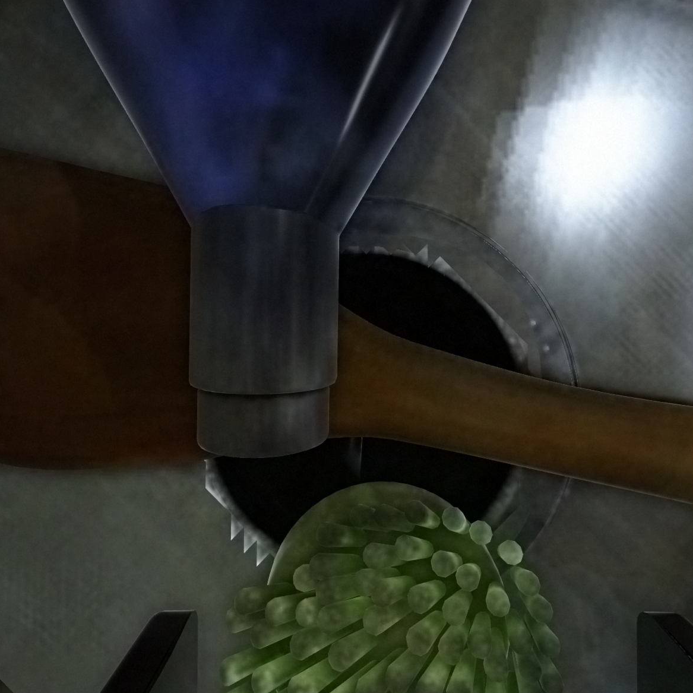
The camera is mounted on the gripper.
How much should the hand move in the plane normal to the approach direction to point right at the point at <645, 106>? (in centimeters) Right by 6.8 cm, up by 12.1 cm
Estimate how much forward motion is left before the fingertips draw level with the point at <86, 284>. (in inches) Approximately 0.6 in
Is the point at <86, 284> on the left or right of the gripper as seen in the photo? Left
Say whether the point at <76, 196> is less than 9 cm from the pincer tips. No
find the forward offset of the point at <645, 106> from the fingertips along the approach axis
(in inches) Approximately 1.0 in
